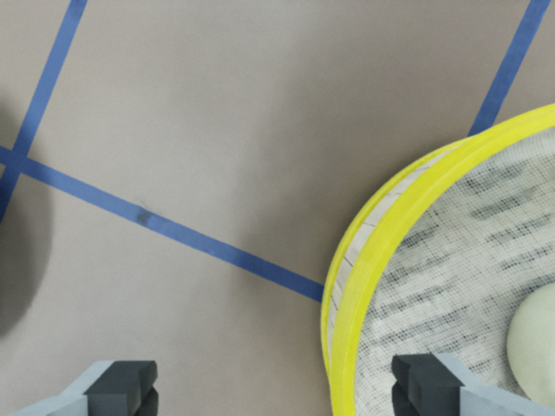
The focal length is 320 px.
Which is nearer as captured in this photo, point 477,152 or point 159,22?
point 477,152

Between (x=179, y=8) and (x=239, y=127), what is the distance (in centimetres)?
7.8

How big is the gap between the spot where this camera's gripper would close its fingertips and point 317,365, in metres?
0.11

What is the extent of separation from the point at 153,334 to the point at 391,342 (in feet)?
0.45

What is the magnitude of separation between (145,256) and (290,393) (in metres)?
0.12

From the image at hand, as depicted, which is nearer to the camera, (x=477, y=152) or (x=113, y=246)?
(x=477, y=152)

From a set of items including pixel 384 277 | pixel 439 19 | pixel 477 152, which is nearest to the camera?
pixel 477 152

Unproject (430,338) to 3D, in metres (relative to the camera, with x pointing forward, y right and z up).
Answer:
(0.156, 0.075, -0.064)

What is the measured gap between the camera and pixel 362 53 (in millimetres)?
180

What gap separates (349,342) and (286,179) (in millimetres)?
96

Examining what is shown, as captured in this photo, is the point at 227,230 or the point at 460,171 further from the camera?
the point at 227,230

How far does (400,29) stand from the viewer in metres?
0.18

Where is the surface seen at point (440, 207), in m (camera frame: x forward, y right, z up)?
(0.154, 0.079, 0.000)

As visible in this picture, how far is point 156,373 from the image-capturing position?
0.278 feet

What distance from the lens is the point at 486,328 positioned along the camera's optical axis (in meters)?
0.15

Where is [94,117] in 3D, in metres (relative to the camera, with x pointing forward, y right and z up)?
(0.190, -0.109, 0.054)

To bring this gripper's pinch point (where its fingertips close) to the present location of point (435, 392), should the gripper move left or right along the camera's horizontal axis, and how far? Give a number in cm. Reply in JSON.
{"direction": "right", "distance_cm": 3.5}

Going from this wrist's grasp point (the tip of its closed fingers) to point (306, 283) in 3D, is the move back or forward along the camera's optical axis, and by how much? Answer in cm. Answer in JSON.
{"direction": "forward", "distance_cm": 9.8}

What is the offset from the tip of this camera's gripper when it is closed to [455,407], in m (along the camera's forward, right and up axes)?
(-0.019, 0.039, 0.004)

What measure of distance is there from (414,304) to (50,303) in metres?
0.21

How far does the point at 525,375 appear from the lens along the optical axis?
0.451 feet

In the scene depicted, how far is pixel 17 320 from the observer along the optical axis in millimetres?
196

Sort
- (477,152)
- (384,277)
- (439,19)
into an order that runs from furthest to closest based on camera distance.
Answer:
(439,19)
(384,277)
(477,152)

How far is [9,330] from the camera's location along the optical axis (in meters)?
0.20

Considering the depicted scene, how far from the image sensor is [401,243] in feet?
0.51

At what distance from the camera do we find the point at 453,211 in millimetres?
153

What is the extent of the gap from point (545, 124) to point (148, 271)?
20.1 cm
